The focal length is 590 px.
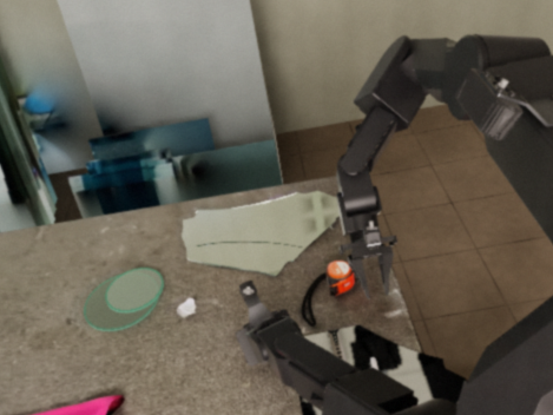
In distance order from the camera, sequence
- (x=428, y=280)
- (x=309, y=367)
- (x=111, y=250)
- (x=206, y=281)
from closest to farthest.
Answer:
(x=309, y=367)
(x=206, y=281)
(x=111, y=250)
(x=428, y=280)

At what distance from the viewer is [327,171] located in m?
2.870

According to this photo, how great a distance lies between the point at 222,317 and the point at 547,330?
75.7 cm

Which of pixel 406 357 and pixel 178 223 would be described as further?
pixel 178 223

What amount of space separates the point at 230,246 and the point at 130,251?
9.91 inches

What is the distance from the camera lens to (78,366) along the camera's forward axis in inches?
46.33

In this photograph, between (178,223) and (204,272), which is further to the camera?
(178,223)

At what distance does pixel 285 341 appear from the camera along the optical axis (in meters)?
0.913

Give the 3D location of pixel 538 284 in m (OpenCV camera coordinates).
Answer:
(0.947, 0.279, 2.124)

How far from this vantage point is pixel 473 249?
231.0 centimetres

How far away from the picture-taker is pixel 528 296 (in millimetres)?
2089

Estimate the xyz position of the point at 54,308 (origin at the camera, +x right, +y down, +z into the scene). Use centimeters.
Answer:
(-49.2, 22.3, 131.5)

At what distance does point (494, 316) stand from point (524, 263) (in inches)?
11.62

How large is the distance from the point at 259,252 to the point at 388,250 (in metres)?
0.385

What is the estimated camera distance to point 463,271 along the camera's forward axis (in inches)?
87.69

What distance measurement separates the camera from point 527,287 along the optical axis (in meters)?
2.123

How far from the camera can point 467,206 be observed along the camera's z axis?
251.0 cm
